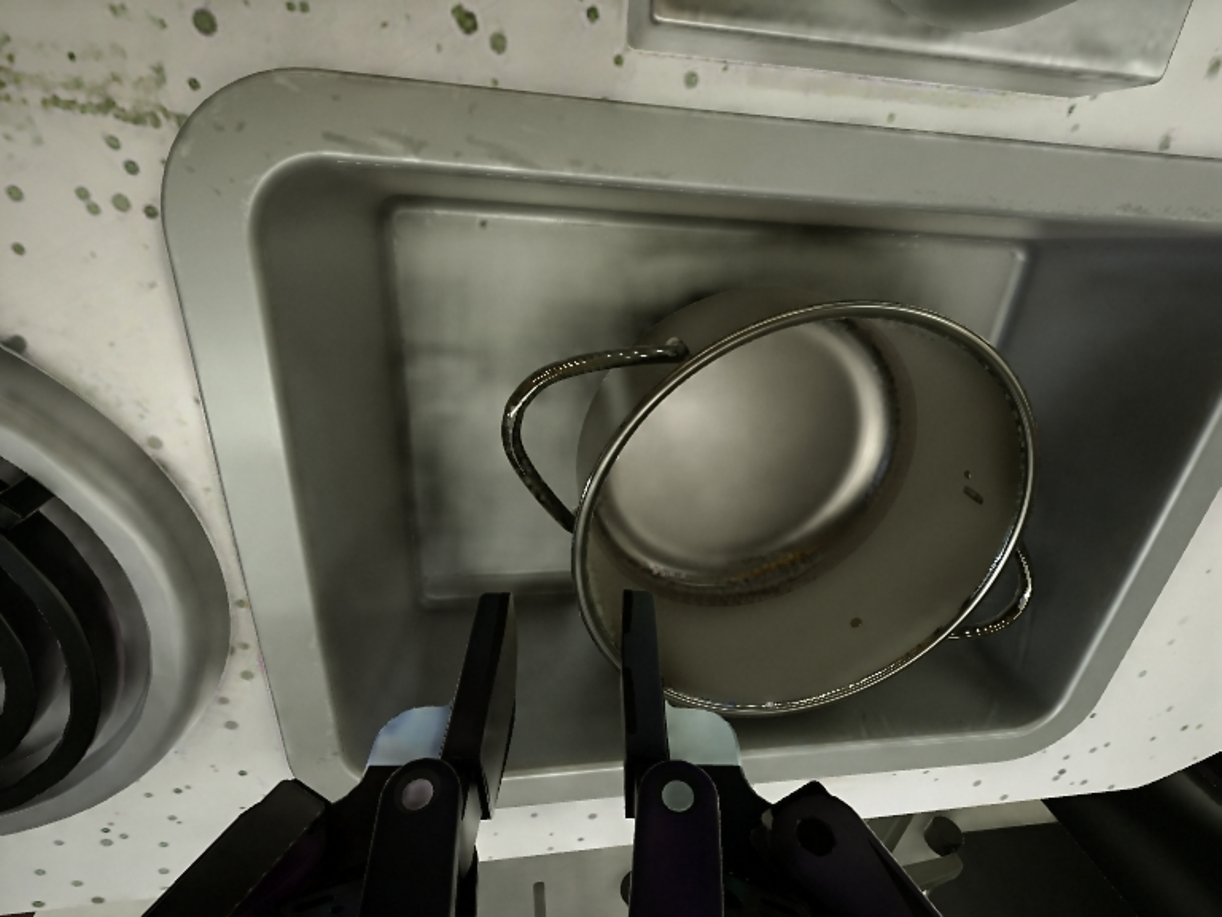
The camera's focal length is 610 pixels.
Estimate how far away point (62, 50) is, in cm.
9.4
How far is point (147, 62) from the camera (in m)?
0.097
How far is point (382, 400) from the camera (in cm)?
18.0
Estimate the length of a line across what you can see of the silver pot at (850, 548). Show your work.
Physical span ≈ 12.6 cm
Opposite edges: (573, 584), (1026, 393)
Span in pixels = √((1026 - 573)² + (584 - 393)²) = 492 px
